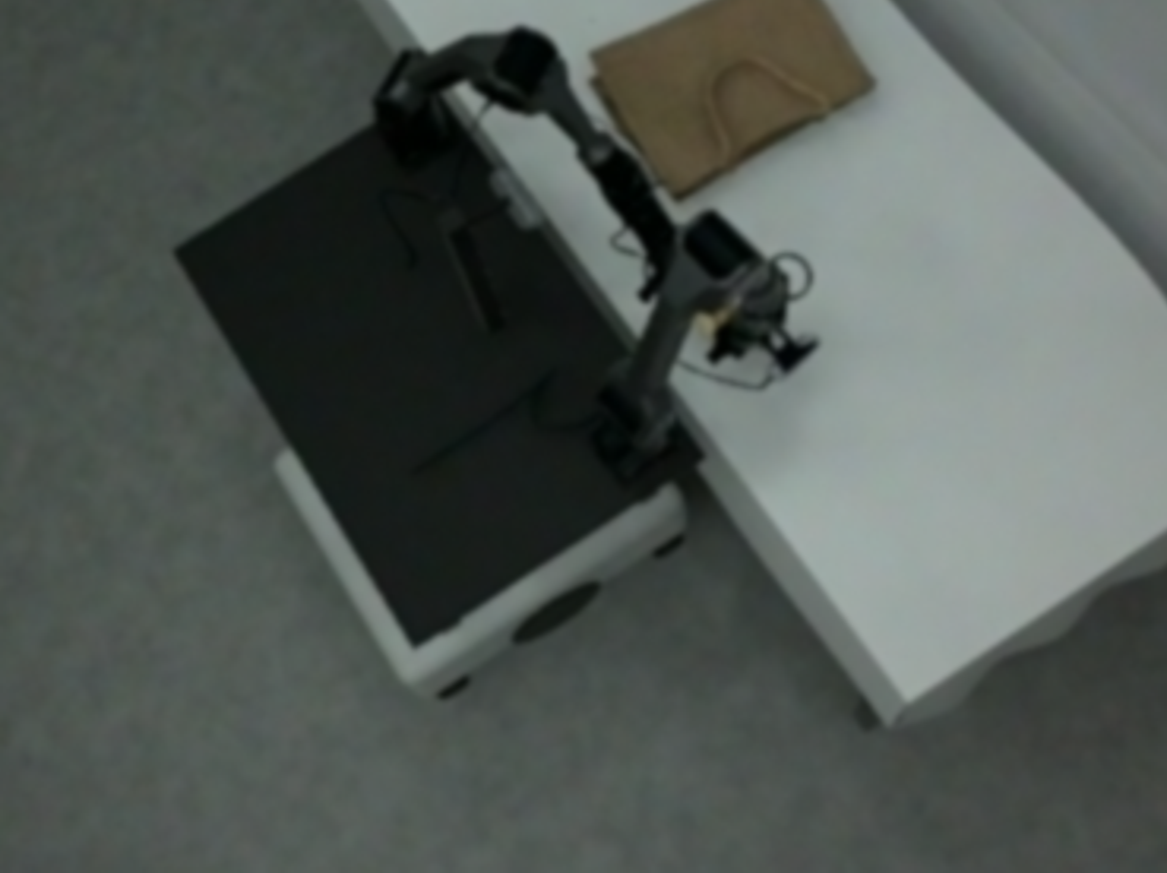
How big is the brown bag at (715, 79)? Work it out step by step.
Physical size ~ 36.6 cm
Endpoints: (625, 135), (831, 10)
Apparent size = sqrt((831 - 625)**2 + (135 - 10)**2) = 241 px
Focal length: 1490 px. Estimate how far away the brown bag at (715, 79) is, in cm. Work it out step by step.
Depth = focal length * physical size / apparent size = 1490 * 36.6 / 241 = 226.3 cm
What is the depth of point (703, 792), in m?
2.711
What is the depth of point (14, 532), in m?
3.103
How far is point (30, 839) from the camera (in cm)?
288.2
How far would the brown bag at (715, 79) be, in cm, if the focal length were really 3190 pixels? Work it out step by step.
Depth = focal length * physical size / apparent size = 3190 * 36.6 / 241 = 484.5 cm
